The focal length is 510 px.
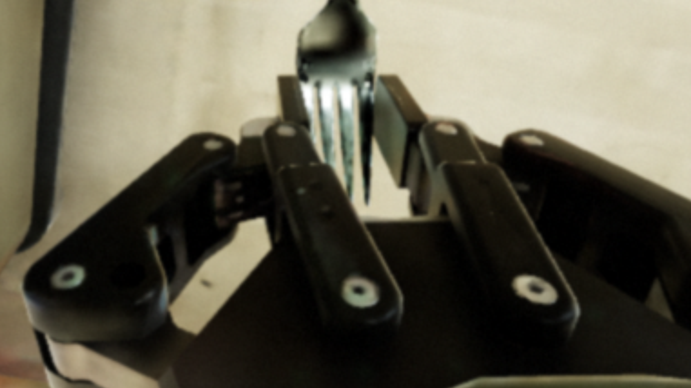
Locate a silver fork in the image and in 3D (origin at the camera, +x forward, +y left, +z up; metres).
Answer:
(327,64), at (0.166, 0.007, 0.044)

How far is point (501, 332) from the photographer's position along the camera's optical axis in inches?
3.31

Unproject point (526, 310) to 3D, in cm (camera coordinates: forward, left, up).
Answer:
(8.1, -2.4, -1.5)

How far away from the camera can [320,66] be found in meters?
0.166

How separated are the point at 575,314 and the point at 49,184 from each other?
0.864 feet

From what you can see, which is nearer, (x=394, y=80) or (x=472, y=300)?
(x=472, y=300)

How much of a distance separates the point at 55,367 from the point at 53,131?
19.7 centimetres

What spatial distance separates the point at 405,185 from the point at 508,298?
6.9cm

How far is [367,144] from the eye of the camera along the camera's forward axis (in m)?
0.172

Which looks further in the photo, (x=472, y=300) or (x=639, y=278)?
(x=639, y=278)

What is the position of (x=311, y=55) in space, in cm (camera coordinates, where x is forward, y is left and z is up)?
(16.3, 1.3, 4.6)

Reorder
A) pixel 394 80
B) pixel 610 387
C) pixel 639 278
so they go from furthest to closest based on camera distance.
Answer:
pixel 394 80 > pixel 639 278 > pixel 610 387

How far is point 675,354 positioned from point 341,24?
114 millimetres

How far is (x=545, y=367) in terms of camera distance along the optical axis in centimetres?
8.2

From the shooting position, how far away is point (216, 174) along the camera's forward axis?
112mm

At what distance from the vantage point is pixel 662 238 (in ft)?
0.362

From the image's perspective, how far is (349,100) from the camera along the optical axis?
0.171 m

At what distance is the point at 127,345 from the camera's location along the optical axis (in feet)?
0.266

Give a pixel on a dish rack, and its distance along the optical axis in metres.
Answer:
(11, 51), 0.182 metres
